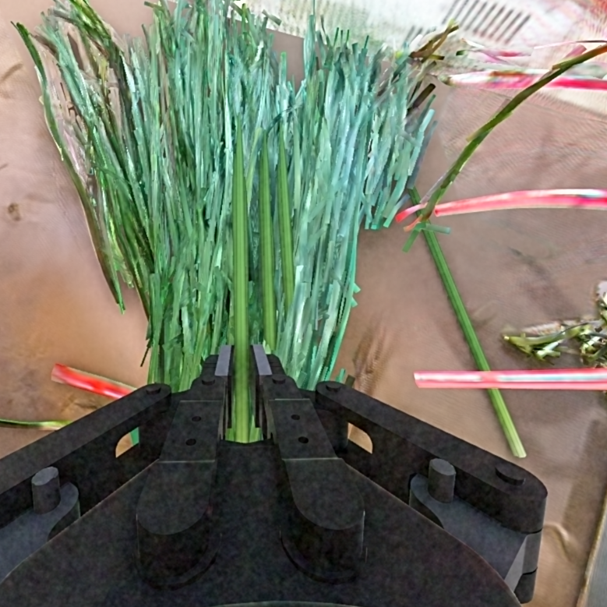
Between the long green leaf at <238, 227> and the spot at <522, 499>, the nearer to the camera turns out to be the spot at <522, 499>.
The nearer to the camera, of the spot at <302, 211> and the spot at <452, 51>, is the spot at <302, 211>.
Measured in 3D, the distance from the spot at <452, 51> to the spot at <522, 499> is 0.560 m.
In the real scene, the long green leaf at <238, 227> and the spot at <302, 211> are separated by 0.055 m, point to point.
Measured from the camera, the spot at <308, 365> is 0.177 m away.
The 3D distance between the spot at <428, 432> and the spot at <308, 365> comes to 0.089 m.
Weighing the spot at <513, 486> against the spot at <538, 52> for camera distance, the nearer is the spot at <513, 486>.
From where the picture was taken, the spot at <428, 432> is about 0.094 m away.
